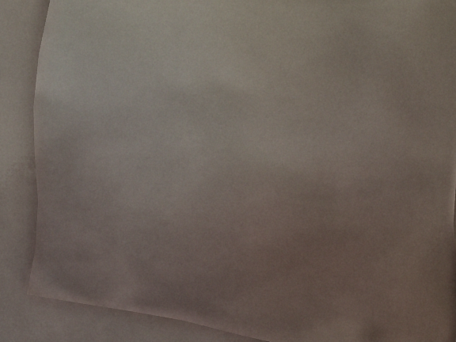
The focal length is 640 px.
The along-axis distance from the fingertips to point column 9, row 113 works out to 8 mm.
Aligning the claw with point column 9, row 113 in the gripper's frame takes 48 mm to the left and 10 mm up.
